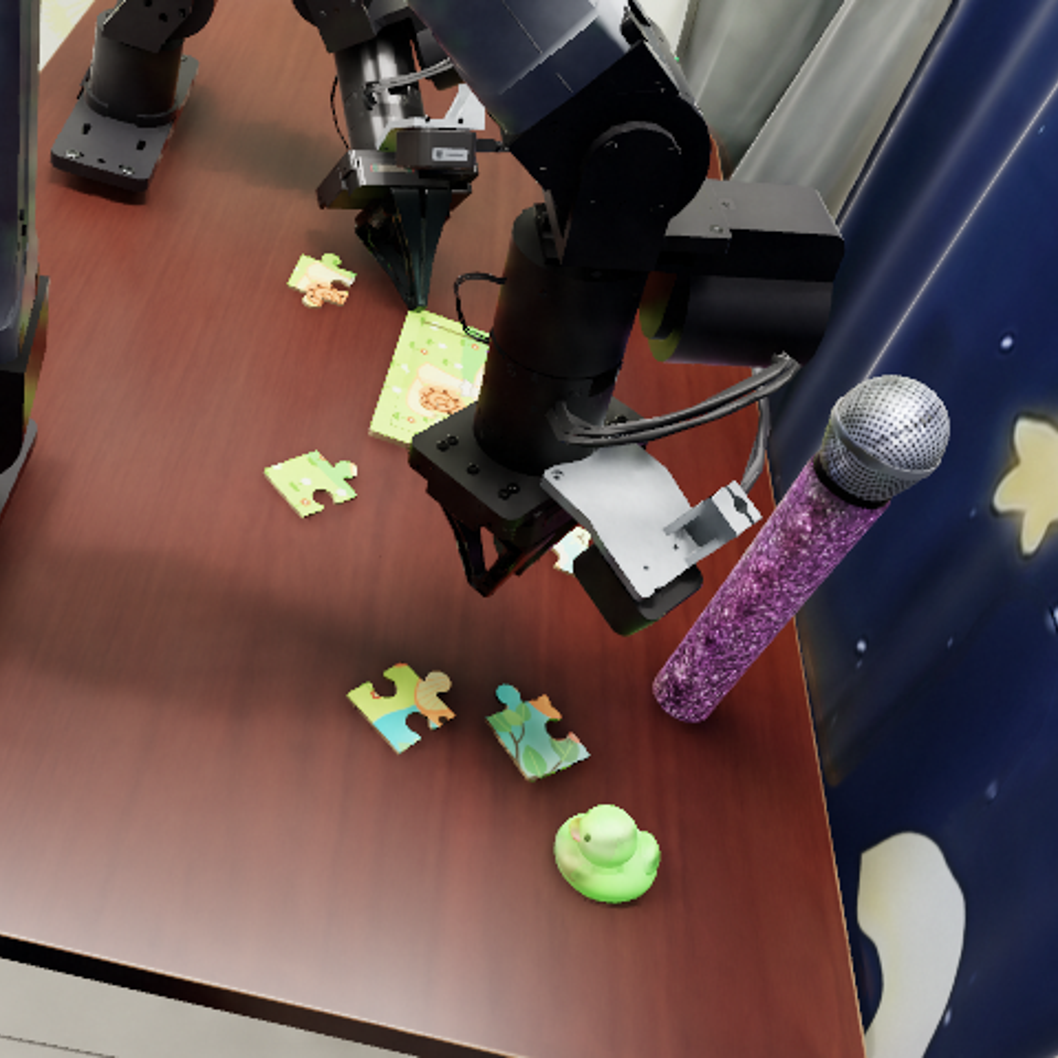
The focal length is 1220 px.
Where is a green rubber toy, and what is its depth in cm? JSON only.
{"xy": [611, 862], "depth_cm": 56.6}
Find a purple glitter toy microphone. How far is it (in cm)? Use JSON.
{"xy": [757, 605], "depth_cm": 60.2}
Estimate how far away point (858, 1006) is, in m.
0.579
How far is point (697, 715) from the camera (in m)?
0.666
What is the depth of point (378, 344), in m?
0.832
